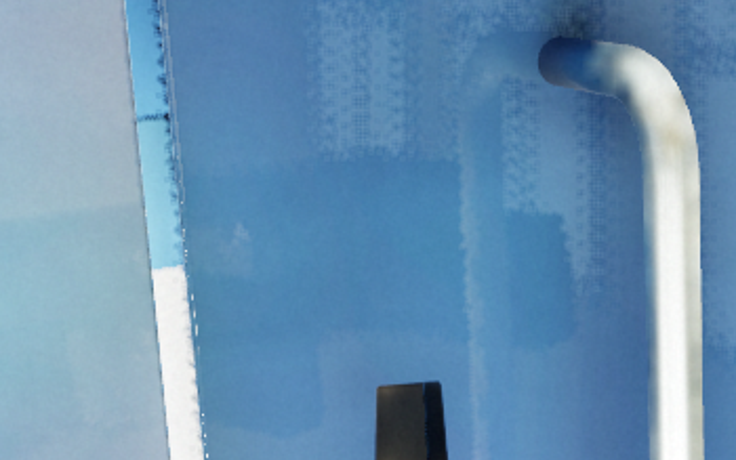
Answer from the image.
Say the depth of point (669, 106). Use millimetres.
164 millimeters
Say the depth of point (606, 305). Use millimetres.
197 millimeters
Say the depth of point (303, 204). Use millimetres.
180 millimeters
